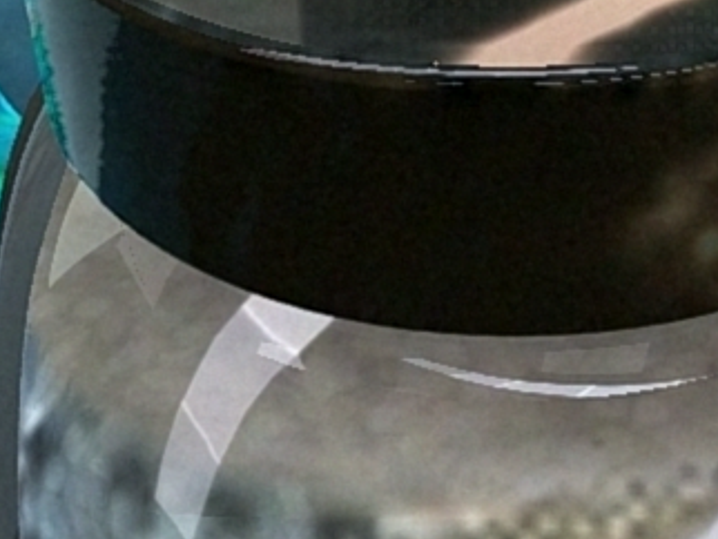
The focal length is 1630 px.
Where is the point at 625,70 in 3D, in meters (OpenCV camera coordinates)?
(0.013, -0.010, 0.081)

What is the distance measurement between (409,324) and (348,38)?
0.02 metres

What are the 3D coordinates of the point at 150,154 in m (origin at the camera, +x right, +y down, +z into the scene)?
(-0.012, -0.006, 0.094)

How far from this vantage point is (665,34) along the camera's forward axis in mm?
83

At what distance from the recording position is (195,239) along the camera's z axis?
96 millimetres

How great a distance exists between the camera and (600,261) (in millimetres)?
88

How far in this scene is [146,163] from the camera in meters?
0.10

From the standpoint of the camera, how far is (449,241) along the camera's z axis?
8.7 cm

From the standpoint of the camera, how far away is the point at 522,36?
0.08 meters

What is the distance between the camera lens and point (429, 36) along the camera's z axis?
84mm

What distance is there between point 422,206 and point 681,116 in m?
0.01

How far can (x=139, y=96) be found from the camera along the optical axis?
0.302 ft

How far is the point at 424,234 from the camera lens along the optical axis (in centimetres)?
8.8

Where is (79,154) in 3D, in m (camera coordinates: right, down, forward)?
(-0.017, -0.007, 0.103)
